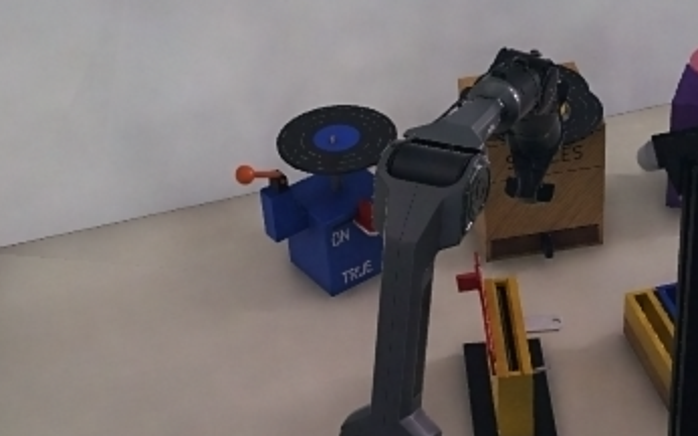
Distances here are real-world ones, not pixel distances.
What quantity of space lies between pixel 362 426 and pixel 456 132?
0.30m

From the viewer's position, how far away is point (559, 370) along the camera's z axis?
1853 mm

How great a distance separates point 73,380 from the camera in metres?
1.91

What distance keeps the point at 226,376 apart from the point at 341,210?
24.9cm

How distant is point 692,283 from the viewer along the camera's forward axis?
1395 millimetres

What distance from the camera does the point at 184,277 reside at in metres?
2.05

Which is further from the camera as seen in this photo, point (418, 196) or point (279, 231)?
point (279, 231)

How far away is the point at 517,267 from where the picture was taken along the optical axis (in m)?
2.02

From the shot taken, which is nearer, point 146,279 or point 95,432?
point 95,432

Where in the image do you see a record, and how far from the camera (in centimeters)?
(307, 142), 194.2 centimeters

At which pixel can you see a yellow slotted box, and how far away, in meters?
[519, 410], 1.719 meters

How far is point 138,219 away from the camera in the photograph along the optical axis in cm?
216.8

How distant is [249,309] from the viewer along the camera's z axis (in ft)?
6.53

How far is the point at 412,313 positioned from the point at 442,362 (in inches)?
17.24

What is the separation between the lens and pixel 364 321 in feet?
6.41

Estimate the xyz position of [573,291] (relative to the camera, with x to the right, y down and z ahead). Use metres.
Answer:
(0.282, 0.092, 1.967)

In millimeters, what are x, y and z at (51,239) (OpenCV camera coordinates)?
(-409, 29, 2147)

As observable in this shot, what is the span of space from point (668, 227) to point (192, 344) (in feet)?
2.10
